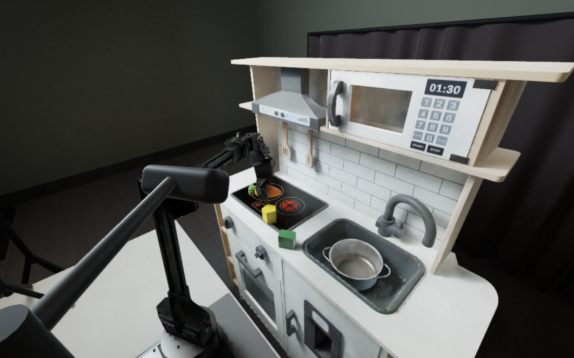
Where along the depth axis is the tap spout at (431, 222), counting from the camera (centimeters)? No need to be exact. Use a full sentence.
Measured from the camera, the tap spout at (431, 222) is 48 cm away.

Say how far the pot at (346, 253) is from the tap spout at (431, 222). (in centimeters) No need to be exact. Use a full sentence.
The Euclidean distance from the pot at (346, 253) to the tap spout at (431, 222) measures 23 cm.

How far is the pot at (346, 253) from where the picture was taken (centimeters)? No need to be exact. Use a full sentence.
Looking through the camera, the pot at (346, 253) is about 64 cm away.

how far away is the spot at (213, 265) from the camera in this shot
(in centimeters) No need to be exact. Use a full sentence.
The picture puts the spot at (213, 265) at a depth of 125 cm.

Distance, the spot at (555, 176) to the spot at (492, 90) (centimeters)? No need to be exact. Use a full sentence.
The Euclidean distance from the spot at (555, 176) to the spot at (492, 90) measures 95 cm.

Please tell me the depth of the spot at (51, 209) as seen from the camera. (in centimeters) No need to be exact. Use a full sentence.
The camera sees the spot at (51, 209) at a depth of 174 cm.

